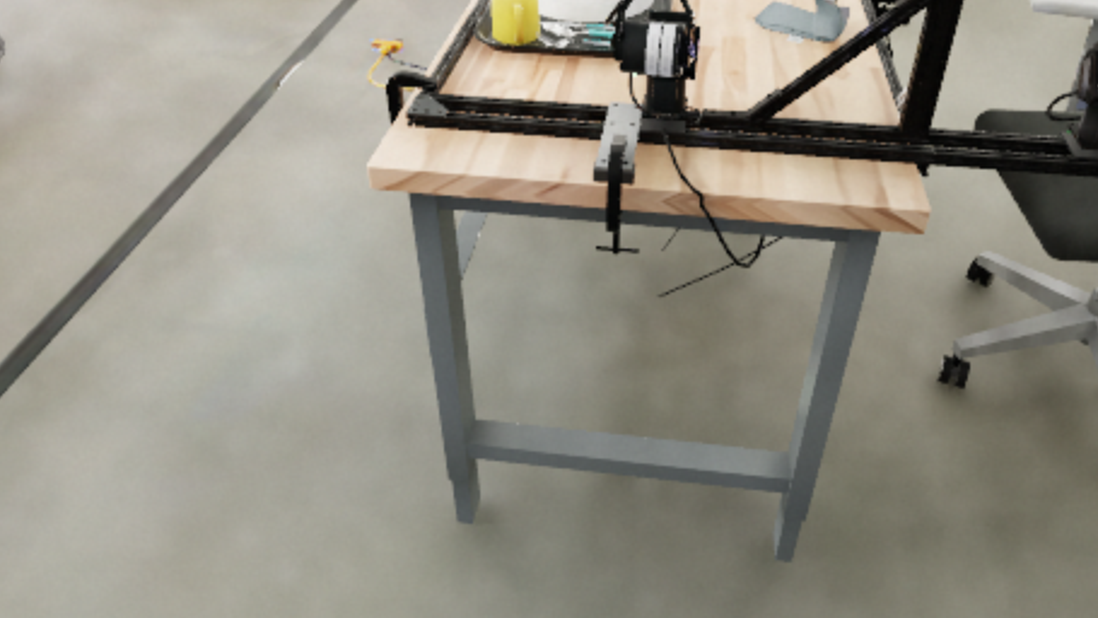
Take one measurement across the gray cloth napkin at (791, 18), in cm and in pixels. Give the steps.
Real span ≈ 17.5 cm
Opposite edges: (752, 18), (848, 18)
Apparent span = 848 - 752 = 96 px
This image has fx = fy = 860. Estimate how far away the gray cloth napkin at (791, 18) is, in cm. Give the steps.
Depth = focal length · real span / apparent span = 860 · 17.5 / 96 = 156.8 cm
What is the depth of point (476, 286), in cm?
228.1
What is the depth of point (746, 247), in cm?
242.8
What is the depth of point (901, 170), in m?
1.195
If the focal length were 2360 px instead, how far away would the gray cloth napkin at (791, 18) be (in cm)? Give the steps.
Depth = focal length · real span / apparent span = 2360 · 17.5 / 96 = 430.2 cm
